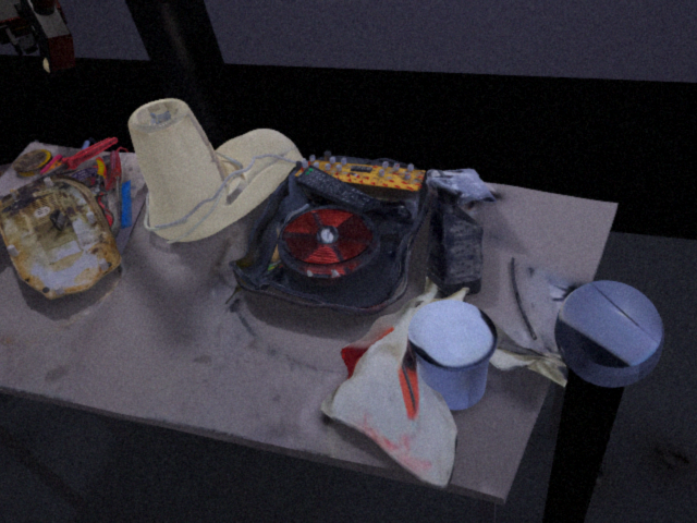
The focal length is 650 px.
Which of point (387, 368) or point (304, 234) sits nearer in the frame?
point (387, 368)

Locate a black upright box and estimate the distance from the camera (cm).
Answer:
(449, 250), 123.3 cm

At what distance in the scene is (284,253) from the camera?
1.25 meters

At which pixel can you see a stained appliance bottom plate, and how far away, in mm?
(66, 263), 1383 mm

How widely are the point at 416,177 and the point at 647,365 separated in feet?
1.98

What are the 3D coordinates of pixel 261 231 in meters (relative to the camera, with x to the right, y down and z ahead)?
(-0.178, -0.062, 1.342)

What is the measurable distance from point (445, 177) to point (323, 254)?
1.023 feet

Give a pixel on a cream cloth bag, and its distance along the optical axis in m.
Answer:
[388,361], 1.078 m

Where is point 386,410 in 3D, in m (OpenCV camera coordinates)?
(0.060, 0.238, 1.034)

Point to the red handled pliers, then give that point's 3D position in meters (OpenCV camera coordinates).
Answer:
(96, 148), at (-0.637, -0.285, 1.661)

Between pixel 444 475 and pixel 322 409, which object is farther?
pixel 322 409

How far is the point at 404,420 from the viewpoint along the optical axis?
1.02 m

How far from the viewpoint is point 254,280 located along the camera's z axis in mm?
1272

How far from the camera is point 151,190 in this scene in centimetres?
138.8

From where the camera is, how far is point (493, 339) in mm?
947

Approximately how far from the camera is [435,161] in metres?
3.01

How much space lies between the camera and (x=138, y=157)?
1.34 m

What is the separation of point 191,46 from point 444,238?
3.168 feet

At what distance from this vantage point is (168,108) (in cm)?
135.3

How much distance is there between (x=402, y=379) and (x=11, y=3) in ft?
3.87

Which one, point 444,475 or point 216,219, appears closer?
point 444,475

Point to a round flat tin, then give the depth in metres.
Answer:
[26,160], 1.694 metres
